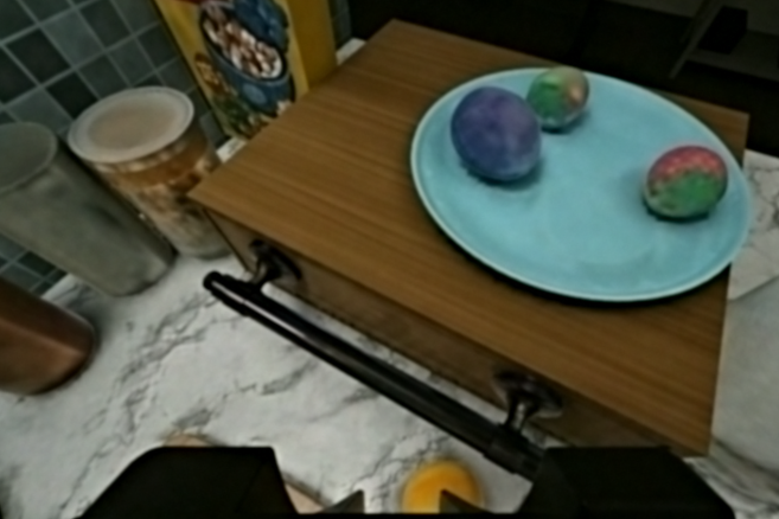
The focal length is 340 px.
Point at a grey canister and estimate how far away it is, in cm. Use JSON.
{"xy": [88, 234], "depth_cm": 29.5}
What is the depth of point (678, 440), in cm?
18.7
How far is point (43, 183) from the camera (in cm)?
25.4
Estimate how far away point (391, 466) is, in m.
0.288
